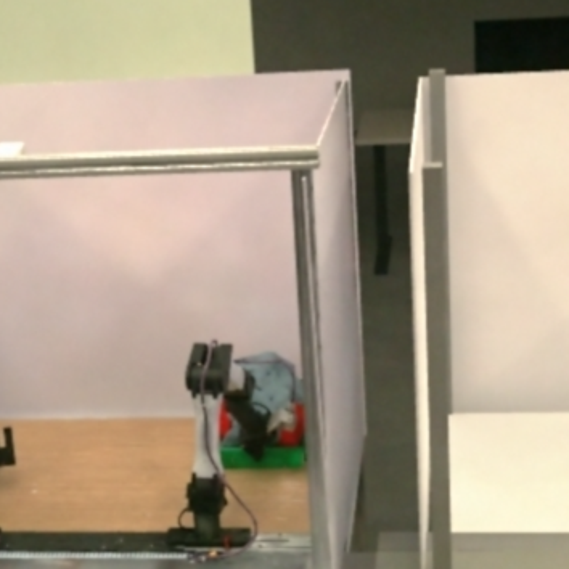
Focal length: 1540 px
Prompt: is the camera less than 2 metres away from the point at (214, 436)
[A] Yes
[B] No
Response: B

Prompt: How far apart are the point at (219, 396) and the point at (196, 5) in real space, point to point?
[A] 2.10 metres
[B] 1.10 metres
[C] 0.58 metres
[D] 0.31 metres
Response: B

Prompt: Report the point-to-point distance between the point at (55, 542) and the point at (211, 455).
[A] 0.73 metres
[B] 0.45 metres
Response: B

